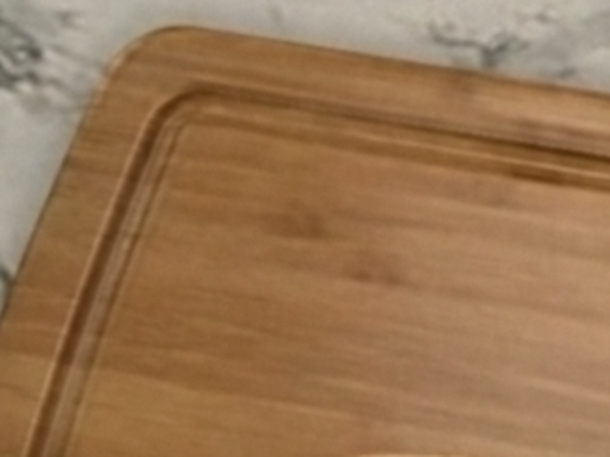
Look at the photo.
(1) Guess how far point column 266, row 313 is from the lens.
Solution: 318 mm or so.
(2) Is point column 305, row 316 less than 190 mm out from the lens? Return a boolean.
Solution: false
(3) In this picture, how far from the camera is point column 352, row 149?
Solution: Looks like 327 mm.
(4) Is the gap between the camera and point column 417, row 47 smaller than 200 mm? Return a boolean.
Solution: false
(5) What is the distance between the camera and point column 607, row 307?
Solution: Approximately 314 mm.
